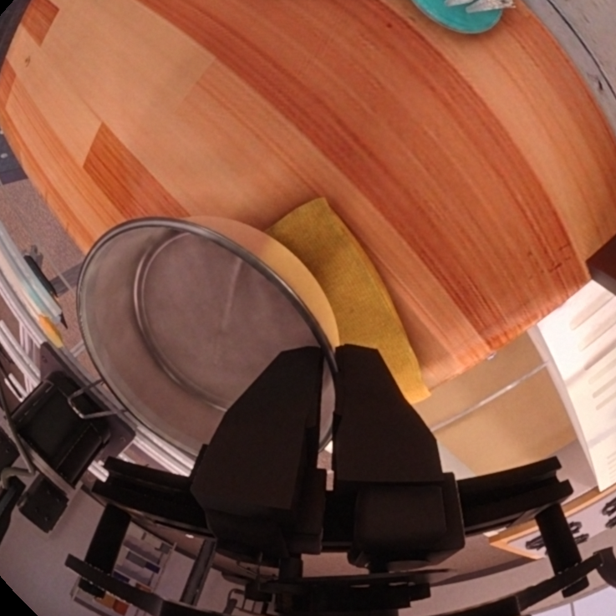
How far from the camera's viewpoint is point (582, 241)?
3.42 inches

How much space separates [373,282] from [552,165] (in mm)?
88

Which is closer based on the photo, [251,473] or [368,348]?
[251,473]

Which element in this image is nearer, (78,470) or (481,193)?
(481,193)

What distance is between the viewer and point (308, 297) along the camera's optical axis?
0.071 metres

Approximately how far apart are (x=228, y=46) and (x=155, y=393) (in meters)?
0.145

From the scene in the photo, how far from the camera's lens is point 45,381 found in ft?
0.690

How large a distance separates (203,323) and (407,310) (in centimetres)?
8.2

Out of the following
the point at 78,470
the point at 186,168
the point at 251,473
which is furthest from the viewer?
the point at 78,470

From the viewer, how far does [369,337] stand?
121mm

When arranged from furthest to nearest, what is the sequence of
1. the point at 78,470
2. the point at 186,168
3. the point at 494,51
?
the point at 78,470, the point at 186,168, the point at 494,51

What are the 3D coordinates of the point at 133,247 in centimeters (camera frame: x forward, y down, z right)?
(8.8, -1.9, -5.9)

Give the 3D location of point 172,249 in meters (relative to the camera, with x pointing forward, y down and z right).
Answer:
(0.095, -0.020, -0.047)

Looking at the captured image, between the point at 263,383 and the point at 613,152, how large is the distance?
6.17 inches

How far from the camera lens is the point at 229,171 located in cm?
10.8

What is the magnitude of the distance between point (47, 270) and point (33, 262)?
3.794 feet

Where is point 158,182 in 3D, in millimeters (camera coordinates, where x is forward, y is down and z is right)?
(116, -56, -69)

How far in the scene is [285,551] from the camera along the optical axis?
1.60 inches

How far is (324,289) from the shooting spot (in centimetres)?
11.5

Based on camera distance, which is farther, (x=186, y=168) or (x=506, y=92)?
(x=186, y=168)

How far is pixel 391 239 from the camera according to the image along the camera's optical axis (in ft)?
0.356

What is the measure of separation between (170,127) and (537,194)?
0.153 metres

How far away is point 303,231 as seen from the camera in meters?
0.105
